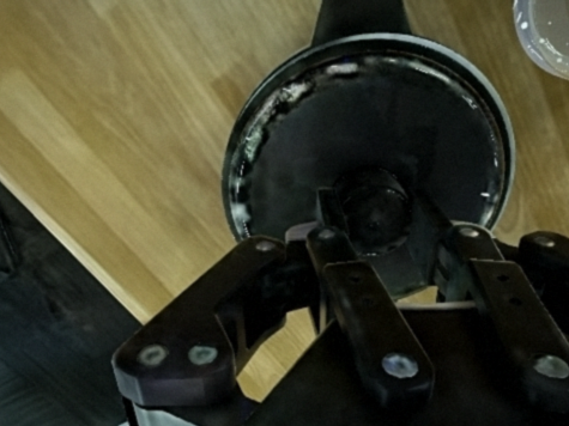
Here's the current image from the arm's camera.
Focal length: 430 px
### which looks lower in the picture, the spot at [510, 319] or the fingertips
The spot at [510, 319].

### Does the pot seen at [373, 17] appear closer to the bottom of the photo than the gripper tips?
No.

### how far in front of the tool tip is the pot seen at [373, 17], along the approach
2.2 cm.

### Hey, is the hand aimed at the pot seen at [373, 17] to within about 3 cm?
No.

